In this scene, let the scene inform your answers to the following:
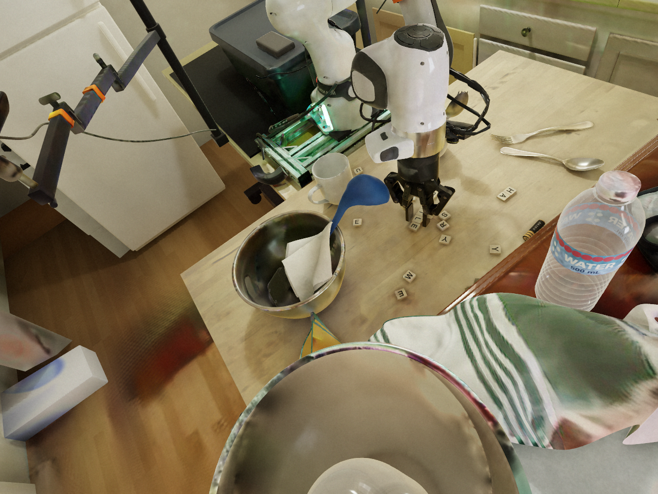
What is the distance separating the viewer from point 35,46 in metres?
1.505

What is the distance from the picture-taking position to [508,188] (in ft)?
2.503

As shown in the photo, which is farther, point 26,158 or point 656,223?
point 26,158

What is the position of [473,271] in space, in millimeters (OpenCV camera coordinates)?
(267, 45, 683)

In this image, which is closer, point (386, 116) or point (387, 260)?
point (387, 260)

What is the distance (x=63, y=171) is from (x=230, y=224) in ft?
2.868

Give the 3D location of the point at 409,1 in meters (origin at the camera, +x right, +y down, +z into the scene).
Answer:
(0.131, -0.395, 0.594)

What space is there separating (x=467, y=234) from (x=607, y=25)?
980 mm

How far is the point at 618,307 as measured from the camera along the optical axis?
1.431ft

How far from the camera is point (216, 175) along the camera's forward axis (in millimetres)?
2331

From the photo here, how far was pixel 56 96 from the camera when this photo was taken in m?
0.604

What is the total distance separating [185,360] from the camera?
1811 mm

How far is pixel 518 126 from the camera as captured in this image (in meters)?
0.864

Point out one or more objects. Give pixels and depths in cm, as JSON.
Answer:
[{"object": "water bottle", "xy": [594, 244], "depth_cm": 32.9}, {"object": "silver fork", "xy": [521, 137], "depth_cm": 83.6}, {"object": "white mug", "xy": [332, 183], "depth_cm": 79.5}, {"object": "silver spoon", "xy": [583, 166], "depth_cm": 74.7}, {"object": "white paper towel", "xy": [299, 264], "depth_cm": 67.6}, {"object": "blue ladle", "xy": [364, 184], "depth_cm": 64.4}]

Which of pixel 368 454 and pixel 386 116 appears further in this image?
pixel 386 116

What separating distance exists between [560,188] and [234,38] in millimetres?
1149

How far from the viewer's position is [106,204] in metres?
2.023

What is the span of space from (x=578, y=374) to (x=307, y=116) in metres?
0.961
